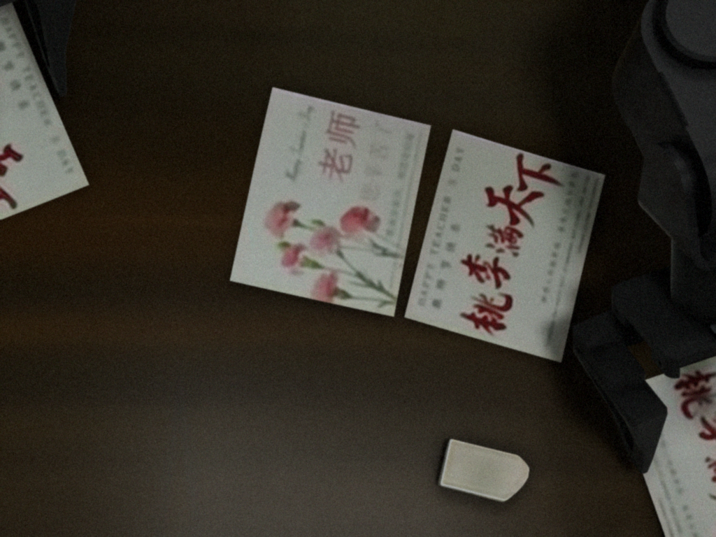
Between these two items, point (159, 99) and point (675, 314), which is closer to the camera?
point (675, 314)

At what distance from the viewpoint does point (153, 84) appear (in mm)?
846

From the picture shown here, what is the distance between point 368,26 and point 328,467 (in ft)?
0.807

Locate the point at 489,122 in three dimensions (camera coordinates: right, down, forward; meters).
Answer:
(0.074, -0.082, 0.874)

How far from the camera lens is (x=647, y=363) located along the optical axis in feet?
2.843

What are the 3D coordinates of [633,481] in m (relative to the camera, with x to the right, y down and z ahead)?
(0.151, 0.117, 0.854)

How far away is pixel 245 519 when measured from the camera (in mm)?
817

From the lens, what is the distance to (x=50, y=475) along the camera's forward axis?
31.66 inches

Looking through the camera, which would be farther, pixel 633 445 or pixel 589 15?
pixel 589 15

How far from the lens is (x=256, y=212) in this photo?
2.765ft

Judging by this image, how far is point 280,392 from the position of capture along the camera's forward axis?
2.725ft

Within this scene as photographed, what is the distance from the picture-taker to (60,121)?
833mm

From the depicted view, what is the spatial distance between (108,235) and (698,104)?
0.316 m

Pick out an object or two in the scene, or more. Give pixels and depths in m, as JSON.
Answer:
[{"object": "white eraser", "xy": [480, 467], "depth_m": 0.831}, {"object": "white greeting card", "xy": [513, 213], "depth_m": 0.867}]

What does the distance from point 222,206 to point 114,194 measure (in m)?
0.058

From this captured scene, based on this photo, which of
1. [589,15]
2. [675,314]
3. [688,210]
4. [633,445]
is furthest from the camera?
[589,15]

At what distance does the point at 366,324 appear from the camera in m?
0.844

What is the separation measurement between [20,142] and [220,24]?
0.127 meters
